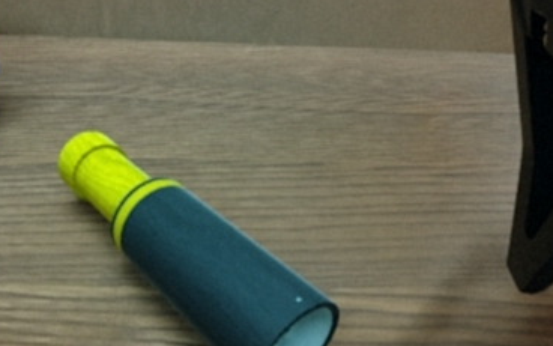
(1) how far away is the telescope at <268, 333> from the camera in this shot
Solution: Approximately 148 millimeters
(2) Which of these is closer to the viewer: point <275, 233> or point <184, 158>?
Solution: Point <275, 233>
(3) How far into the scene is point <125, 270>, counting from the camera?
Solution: Approximately 211 millimeters
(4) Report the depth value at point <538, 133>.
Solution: Approximately 142 millimeters
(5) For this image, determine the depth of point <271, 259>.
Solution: Approximately 174 millimeters
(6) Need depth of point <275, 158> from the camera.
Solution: Approximately 328 millimeters
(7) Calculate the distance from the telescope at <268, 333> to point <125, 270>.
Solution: Approximately 91 millimeters
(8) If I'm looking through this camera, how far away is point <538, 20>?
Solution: Approximately 134 millimeters
